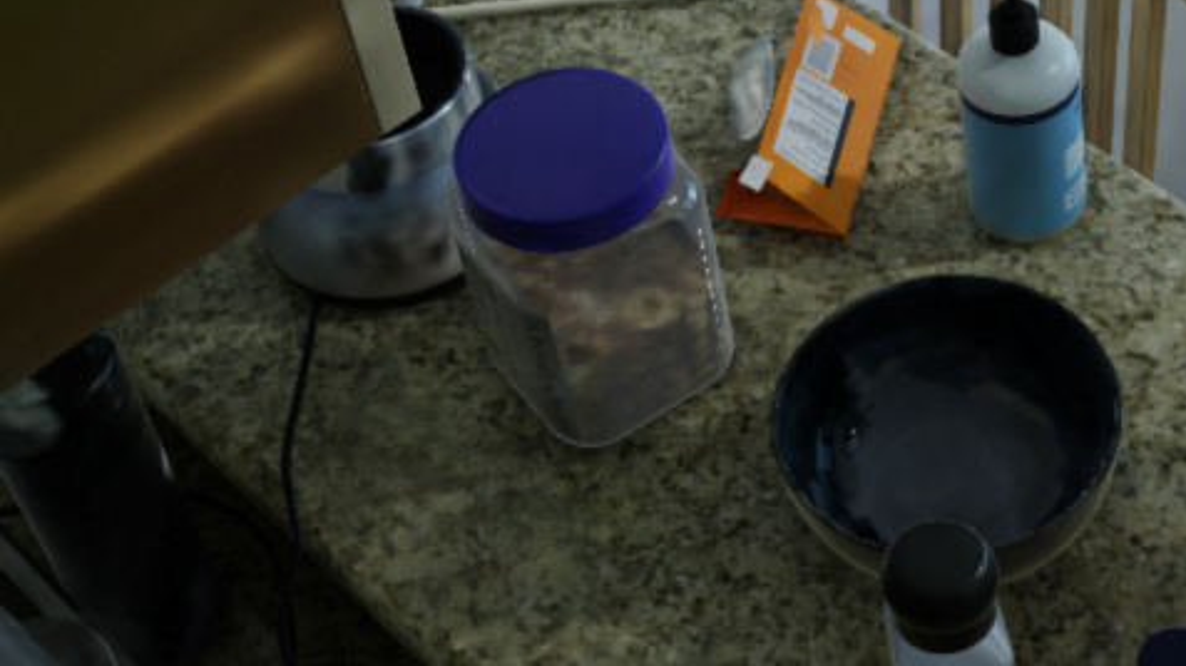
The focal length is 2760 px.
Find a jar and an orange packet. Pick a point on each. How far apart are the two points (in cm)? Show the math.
Jar: at (652, 296), depth ≈ 145.7 cm
Orange packet: at (801, 167), depth ≈ 160.5 cm
Offset across the image ≈ 10.6 cm
Depth offset = 160.5 - 145.7 = 14.8 cm
Total distance = sqrt(offset across the image^2 + depth offset^2) = sqrt(10.6^2 + 14.8^2) = 18.2 cm
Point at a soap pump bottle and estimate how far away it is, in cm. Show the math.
Pixel: (1023, 200)
Edge pixels: (962, 137), (1081, 126)
Span in pixels = sqrt((1081 - 962)^2 + (137 - 126)^2) = 120 px
Real span ≈ 6.6 cm
Distance = focal length * real span / span in pixels = 2760 * 6.6 / 120 = 151.8 cm
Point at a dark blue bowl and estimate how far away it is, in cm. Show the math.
Pixel: (888, 433)
Edge pixels: (771, 419), (1121, 434)
Span in pixels = sqrt((1121 - 771)^2 + (434 - 419)^2) = 350 px
Real span ≈ 18.1 cm
Distance = focal length * real span / span in pixels = 2760 * 18.1 / 350 = 142.7 cm
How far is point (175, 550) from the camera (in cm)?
154.2
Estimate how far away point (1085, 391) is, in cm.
145.6
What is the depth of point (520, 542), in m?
1.476
